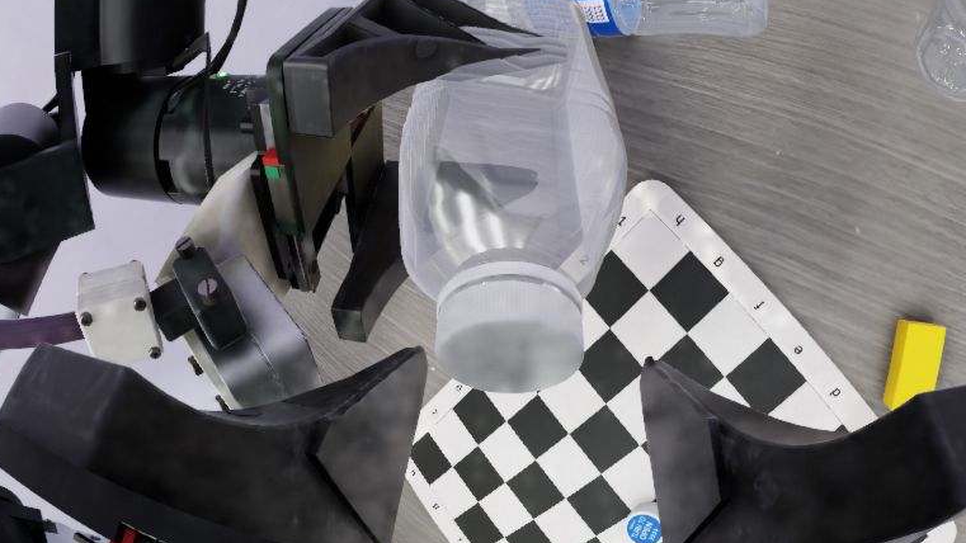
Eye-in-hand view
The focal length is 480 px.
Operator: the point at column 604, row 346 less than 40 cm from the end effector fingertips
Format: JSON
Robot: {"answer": true}
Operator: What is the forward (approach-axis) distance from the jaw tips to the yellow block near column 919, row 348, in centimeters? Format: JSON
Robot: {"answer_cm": 3.3}
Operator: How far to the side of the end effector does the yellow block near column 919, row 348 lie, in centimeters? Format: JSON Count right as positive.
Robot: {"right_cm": 20.9}
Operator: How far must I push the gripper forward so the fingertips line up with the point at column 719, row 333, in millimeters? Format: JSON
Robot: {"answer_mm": 90}
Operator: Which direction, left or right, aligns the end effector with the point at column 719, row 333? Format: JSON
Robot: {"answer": "right"}
